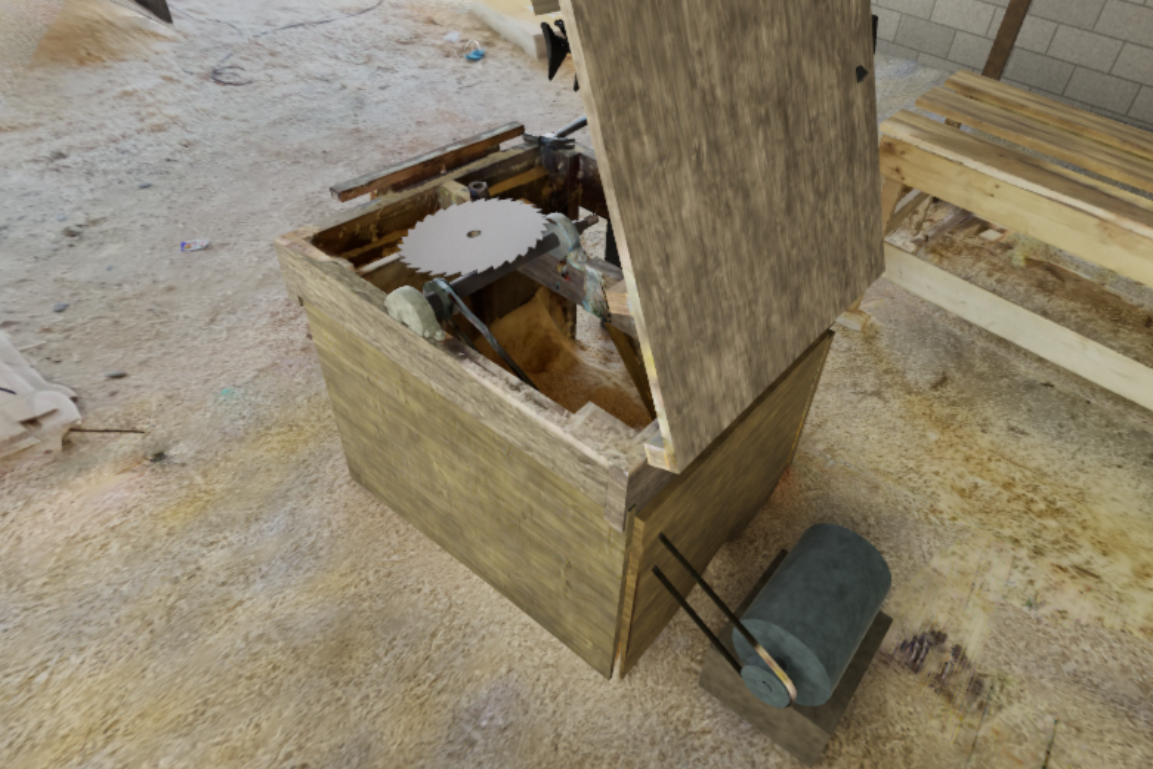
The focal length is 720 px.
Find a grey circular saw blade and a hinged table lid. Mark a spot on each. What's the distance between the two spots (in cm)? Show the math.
Grey circular saw blade: at (498, 235), depth ≈ 146.5 cm
Hinged table lid: at (704, 164), depth ≈ 101.6 cm
Difference in the image plane ≈ 40.6 cm
Depth difference = 146.5 - 101.6 = 44.9 cm
Straight-line distance = √(difference in the image plane² + depth difference²) = √(40.6² + 44.9²) = 60.5 cm
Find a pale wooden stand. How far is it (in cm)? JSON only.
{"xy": [1103, 228], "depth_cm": 193.3}
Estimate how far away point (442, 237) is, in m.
1.477
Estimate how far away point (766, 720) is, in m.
1.459
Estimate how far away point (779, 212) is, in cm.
119.6
